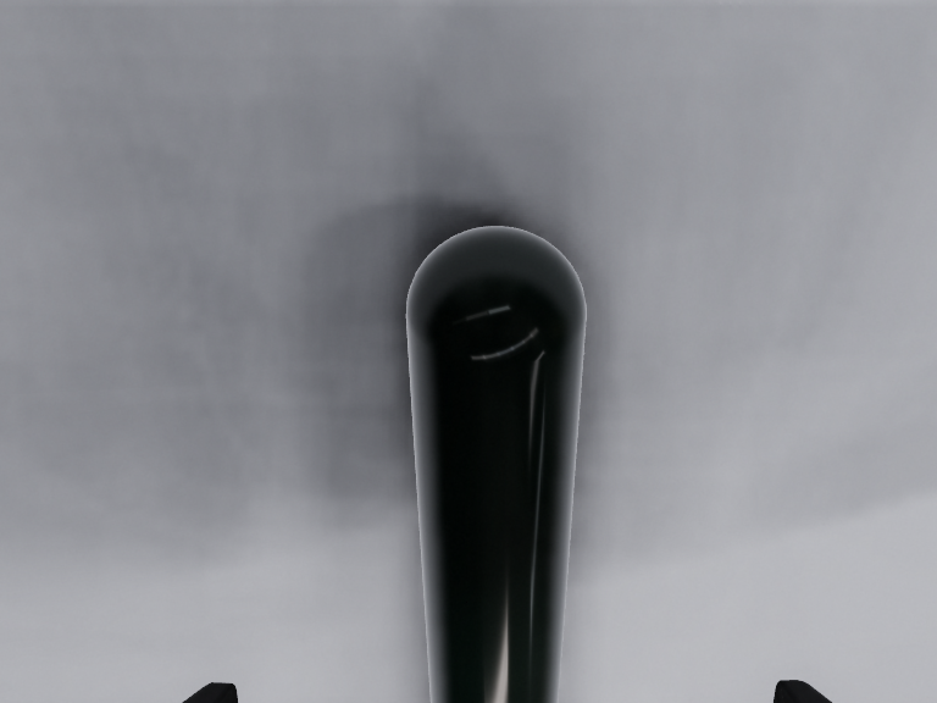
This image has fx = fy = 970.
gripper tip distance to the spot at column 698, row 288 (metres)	0.053
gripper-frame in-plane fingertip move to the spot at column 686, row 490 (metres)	right 0.023, then up 0.018
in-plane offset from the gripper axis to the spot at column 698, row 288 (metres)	right 0.021, then up 0.047
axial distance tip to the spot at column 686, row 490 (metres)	0.021
